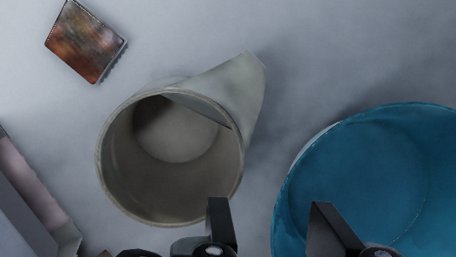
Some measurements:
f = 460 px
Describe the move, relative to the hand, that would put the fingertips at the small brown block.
For the tool tip to get to the small brown block, move it 9.3cm to the left, 5.2cm up and 17.7cm forward.
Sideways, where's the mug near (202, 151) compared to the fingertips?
Measured sideways from the fingers, the position of the mug is 1.8cm to the left.
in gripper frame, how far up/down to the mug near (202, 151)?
In the gripper's frame, the vertical correction needed to align with the mug near (202, 151) is 3.1cm down.
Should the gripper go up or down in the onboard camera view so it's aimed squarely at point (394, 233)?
In my own camera frame, to point at point (394, 233) I have to go down.
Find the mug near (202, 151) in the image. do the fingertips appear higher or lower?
In the image, the fingertips appear lower than the mug near (202, 151).
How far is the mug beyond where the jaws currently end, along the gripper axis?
To be level with the mug, the gripper must still advance 18.9cm.
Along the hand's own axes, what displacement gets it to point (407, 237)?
In the end effector's own frame, reaching point (407, 237) takes a move of 15.4cm to the right, 10.9cm down and 18.9cm forward.
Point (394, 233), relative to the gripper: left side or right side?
Aligning the TCP with point (394, 233) requires a shift to the right.
